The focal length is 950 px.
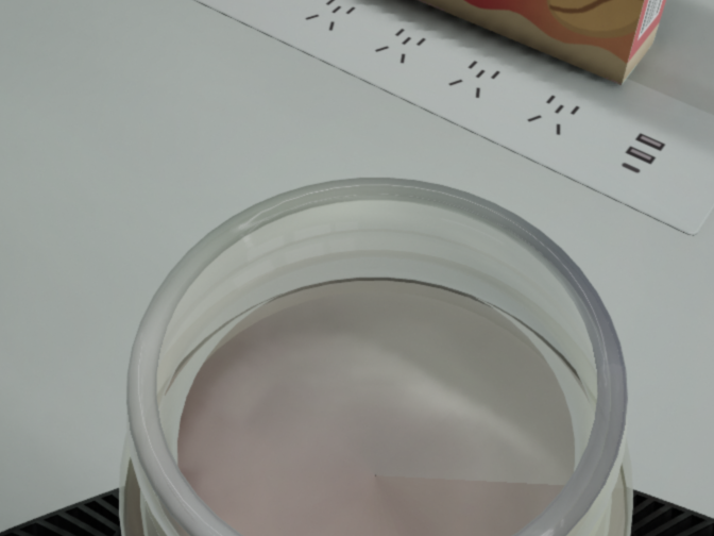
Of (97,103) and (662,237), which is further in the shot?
(97,103)

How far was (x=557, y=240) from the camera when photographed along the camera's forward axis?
0.381m

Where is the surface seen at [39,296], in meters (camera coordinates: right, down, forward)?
(-0.121, 0.011, 0.365)

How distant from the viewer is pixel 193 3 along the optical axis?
1.571ft

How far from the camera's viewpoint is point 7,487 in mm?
316

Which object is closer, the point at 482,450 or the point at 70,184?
the point at 482,450

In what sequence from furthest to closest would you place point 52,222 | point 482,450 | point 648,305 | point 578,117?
point 578,117, point 52,222, point 648,305, point 482,450

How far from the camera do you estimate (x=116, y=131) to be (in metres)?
0.421

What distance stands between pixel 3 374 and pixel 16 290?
0.124ft

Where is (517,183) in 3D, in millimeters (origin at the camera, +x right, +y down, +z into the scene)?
(68, -36, 401)

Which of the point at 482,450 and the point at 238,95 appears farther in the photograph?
the point at 238,95

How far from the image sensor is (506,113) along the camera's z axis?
0.427m

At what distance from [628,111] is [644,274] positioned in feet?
0.307

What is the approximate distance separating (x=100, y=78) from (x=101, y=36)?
0.101 ft

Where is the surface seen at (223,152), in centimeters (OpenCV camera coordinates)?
(-5.8, -5.0, 41.3)

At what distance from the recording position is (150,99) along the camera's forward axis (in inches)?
17.09

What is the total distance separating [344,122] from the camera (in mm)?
424

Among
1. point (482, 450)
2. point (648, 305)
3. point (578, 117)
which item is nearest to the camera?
point (482, 450)

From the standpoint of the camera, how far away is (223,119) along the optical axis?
426 mm

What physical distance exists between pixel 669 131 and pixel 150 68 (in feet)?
0.785

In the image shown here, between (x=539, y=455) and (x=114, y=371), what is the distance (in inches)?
9.27

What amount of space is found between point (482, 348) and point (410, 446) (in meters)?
0.021

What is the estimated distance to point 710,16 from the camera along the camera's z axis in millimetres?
473
